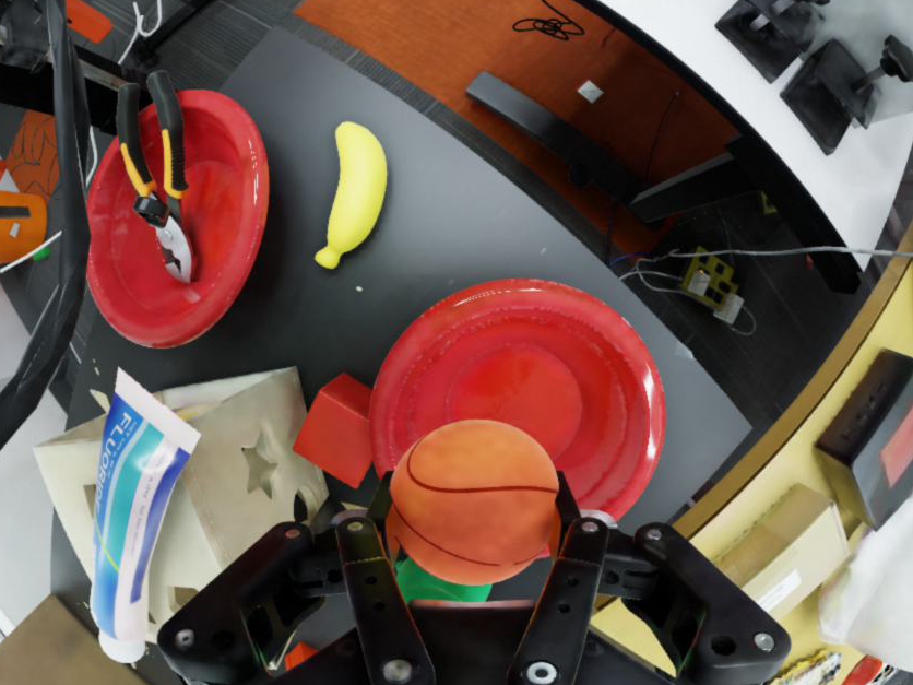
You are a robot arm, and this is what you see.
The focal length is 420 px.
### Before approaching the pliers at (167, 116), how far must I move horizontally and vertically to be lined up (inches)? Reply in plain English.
7.5 in to the left and 7.7 in up should do it.

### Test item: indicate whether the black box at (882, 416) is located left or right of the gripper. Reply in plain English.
The answer is right.

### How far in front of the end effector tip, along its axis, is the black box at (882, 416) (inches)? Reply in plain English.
Approx. 1.9 in.

